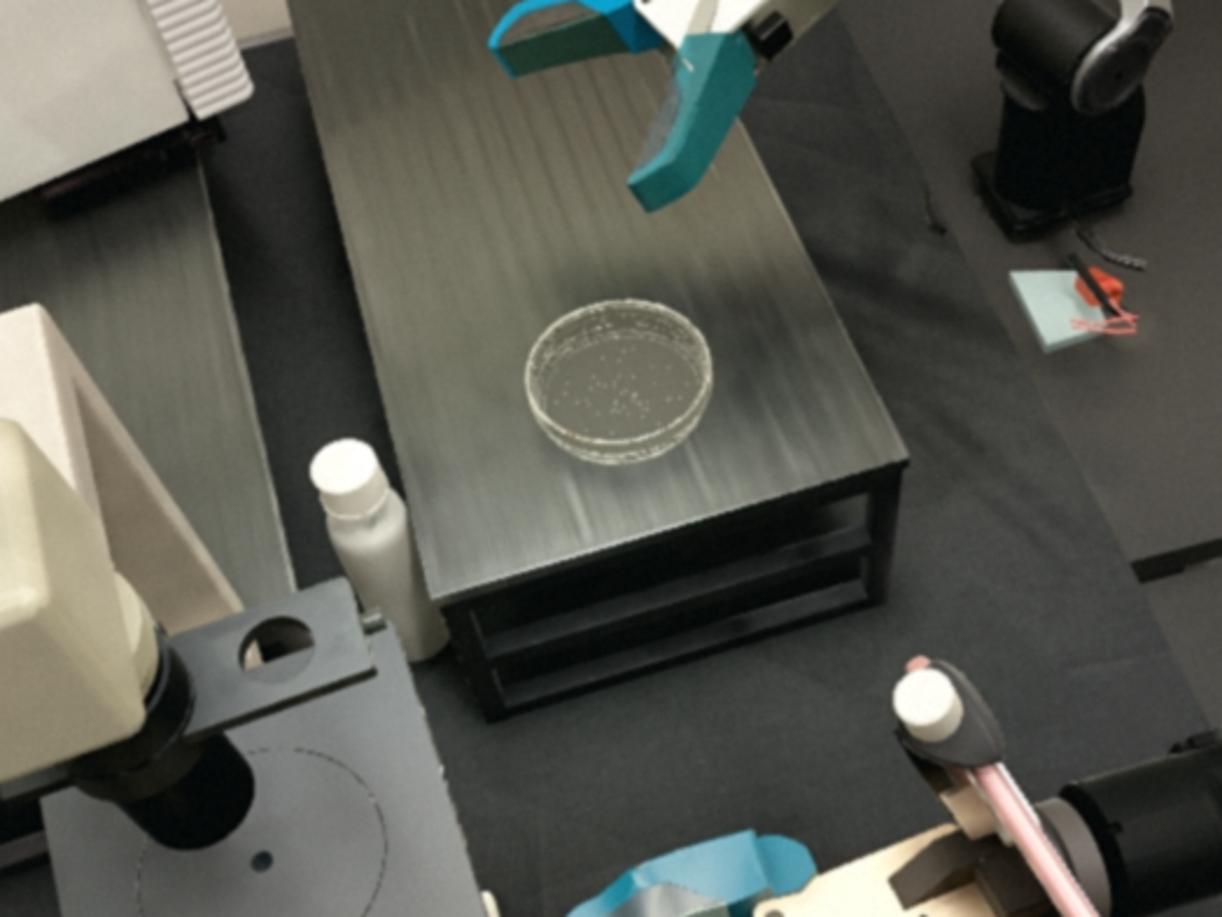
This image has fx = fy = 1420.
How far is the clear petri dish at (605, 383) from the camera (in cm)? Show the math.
True span ~ 10.0 cm
Opposite edges: (529, 396), (711, 359)
Span in pixels = sqrt((711 - 529)**2 + (396 - 359)**2) = 186 px
Depth = focal length * true span / span in pixels = 1420 * 10.0 / 186 = 76.3 cm
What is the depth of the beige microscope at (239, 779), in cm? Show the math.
True span ~ 17.7 cm
Opposite edges: (53, 881), (414, 685)
Span in pixels = sqrt((414 - 53)**2 + (881 - 685)**2) = 411 px
Depth = focal length * true span / span in pixels = 1420 * 17.7 / 411 = 61.2 cm
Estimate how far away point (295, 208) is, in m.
1.105
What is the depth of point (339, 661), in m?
0.484
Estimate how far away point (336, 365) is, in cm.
101.6
